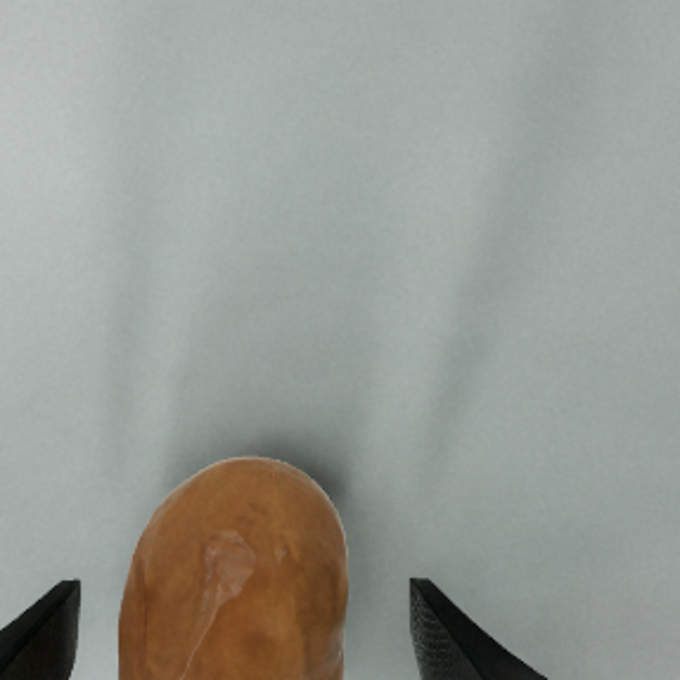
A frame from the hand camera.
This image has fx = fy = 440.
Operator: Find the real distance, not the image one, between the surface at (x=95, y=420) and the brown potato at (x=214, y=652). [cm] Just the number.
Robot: 7.8
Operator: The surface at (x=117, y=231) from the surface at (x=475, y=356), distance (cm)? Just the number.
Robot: 13.1
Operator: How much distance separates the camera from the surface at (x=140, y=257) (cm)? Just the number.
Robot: 13.7
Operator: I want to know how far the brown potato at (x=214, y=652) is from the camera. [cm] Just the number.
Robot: 11.8
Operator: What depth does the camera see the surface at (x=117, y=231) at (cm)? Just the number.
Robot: 13.2
